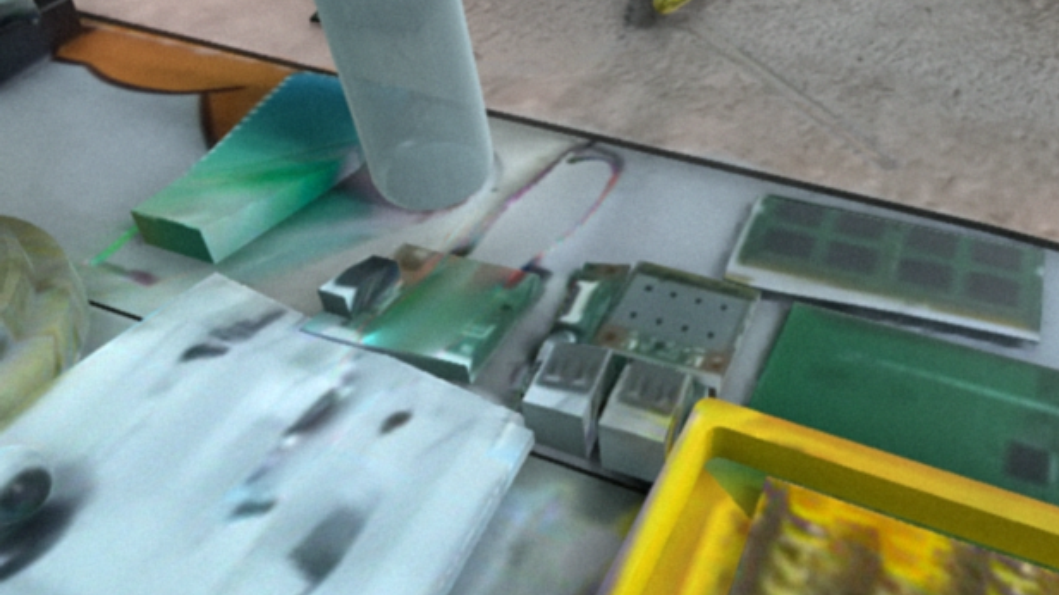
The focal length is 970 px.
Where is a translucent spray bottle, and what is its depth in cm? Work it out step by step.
Position in the image: (413, 0)
Endpoints: (326, 42), (464, 13)
Span in the image = √((464 − 326)² + (42 − 13)²) = 141 px
Physical span ≈ 3.1 cm
Depth = focal length × physical span / span in the image = 970 × 3.1 / 141 = 21.3 cm
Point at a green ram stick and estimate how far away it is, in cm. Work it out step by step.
Position in the image: (863, 279)
Endpoints: (737, 238), (1041, 297)
Span in the image = √((1041 − 737)² + (297 − 238)²) = 310 px
Physical span ≈ 7.0 cm
Depth = focal length × physical span / span in the image = 970 × 7.0 / 310 = 21.9 cm
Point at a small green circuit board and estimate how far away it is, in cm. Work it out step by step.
Position in the image: (427, 334)
Endpoints: (325, 284), (510, 331)
Span in the image = √((510 − 325)² + (331 − 284)²) = 191 px
Physical span ≈ 4.1 cm
Depth = focal length × physical span / span in the image = 970 × 4.1 / 191 = 20.8 cm
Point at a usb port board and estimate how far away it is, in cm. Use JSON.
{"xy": [628, 410], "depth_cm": 18.1}
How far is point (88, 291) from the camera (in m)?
0.227
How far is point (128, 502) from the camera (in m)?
0.178
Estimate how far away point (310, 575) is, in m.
0.167
